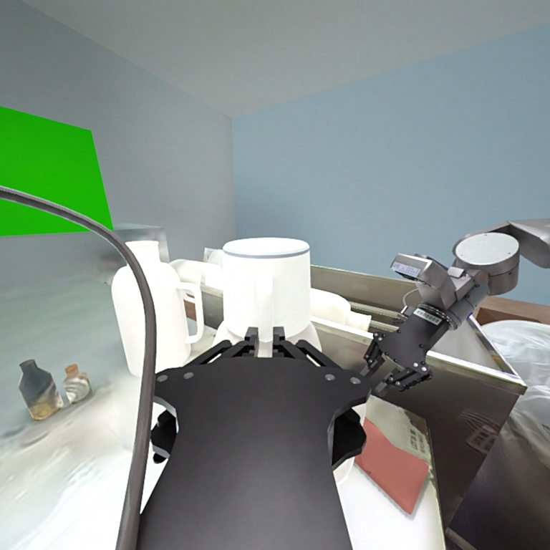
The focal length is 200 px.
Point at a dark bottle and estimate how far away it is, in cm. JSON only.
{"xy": [31, 382], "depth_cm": 31.2}
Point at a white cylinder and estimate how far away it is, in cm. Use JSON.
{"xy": [263, 269], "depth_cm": 15.0}
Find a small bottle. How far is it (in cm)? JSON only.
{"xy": [75, 385], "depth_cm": 35.0}
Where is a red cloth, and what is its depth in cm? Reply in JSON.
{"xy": [384, 460], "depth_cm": 27.6}
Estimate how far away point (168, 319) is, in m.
0.41
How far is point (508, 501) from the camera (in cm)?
40.7
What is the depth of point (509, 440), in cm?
40.8
